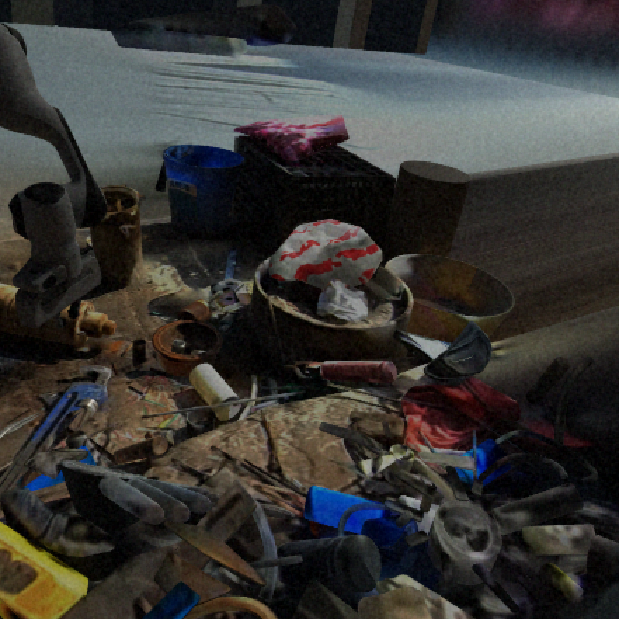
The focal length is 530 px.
### Please determine whether the grey work glove @ x=132, y=494 is closer to the camera than the blue plastic bucket @ x=207, y=201. Write 1 for yes and 0 for no.
1

### If you measured from the camera, how much farther would the surface at x=107, y=223 be than the surface at x=42, y=456, in feet? A rough figure will do.
2

### How far do you reckon the grey work glove @ x=132, y=494 is from the blue plastic bucket @ x=207, y=201, in feet? A rough figure will do.
4

### Assess if the surface at x=52, y=298 is at a larger distance from the camera than the surface at x=376, y=301. Write 1 for yes and 0 for no.
0

